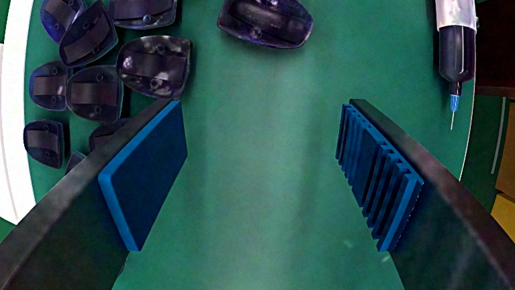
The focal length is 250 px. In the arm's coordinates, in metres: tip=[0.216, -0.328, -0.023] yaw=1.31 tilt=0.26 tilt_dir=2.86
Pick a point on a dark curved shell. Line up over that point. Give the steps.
Dark curved shell: pixel (281, 22)
Going straight down, the gripper lands at: (261, 114)
Gap right in the picture ~ 0.011 m
Gap up in the picture ~ 0.051 m
Picture right, in the arm's axes = (cos(yaw), sin(yaw)) = (cos(1.31), sin(1.31)) = (0.258, 0.966)
Picture up, in the arm's axes = (-sin(yaw), cos(yaw)) = (-0.966, 0.258)
Move = gap right * picture right + gap up * picture up = 0.011 * (0.258, 0.966) + 0.051 * (-0.966, 0.258) = (-0.046, 0.024) m
Target = tip + move = (0.216, -0.328) + (-0.046, 0.024) = (0.170, -0.304) m
Length of the move = sqrt((-0.046)**2 + 0.024**2) = 0.052 m
Lined up before moving (within 0.02 m)? 0.052 >= 0.02, so no
